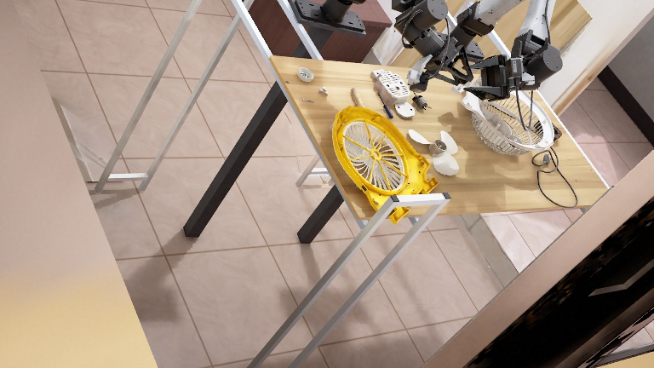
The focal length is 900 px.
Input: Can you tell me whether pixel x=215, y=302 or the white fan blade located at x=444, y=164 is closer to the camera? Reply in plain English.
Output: In the depth comparison of pixel x=215, y=302 and the white fan blade located at x=444, y=164, the closer one is the white fan blade located at x=444, y=164.
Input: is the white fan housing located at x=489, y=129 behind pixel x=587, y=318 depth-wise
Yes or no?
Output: No
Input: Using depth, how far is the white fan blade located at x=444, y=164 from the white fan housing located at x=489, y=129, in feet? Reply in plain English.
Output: The segment joining the white fan blade located at x=444, y=164 and the white fan housing located at x=489, y=129 has a length of 0.8 ft.
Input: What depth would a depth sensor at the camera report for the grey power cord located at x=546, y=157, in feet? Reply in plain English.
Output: In camera coordinates, the grey power cord located at x=546, y=157 has a depth of 7.9 ft.
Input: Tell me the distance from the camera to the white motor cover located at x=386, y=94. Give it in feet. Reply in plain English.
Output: From the viewpoint of this photo, the white motor cover located at x=386, y=94 is 7.2 ft away.
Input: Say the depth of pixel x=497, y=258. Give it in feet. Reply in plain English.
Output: The distance between the camera and pixel x=497, y=258 comes out to 11.8 ft.
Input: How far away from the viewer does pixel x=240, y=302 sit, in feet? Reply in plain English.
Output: The camera is separated from pixel x=240, y=302 by 9.2 ft.
